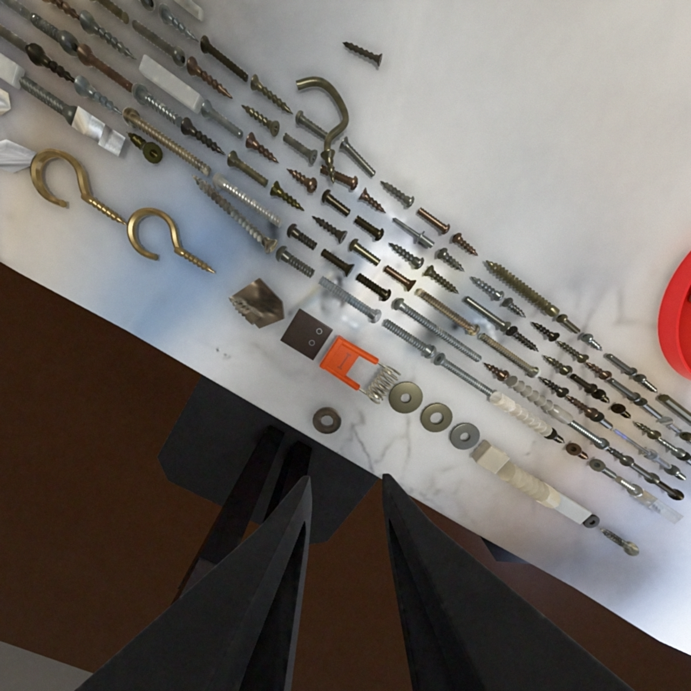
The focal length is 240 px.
Q1. is the screw at (226, 185) on the gripper's right side
A1. No.

Q2. How far the fingers are from the washer at (330, 411)? Use cm. A rough figure will do.
A2. 5 cm.

Q3. Does the brass bolt at (472, 328) lie closer than 20 cm to the tips of the claw?
A3. Yes.

Q4. Check the distance from my fingertips to the spot at (343, 42). Use cm. A rough figure will do.
A4. 19 cm.

Q5. I'm aiming for the spot at (94, 25): left or right from here?
A5. Left.

Q6. Could you estimate how far the screw at (226, 185) is from the camera? Use cm. A rough figure will do.
A6. 12 cm.

Q7. Is the spot at (34, 46) on the left or right of the gripper as seen in the photo?
A7. Left.

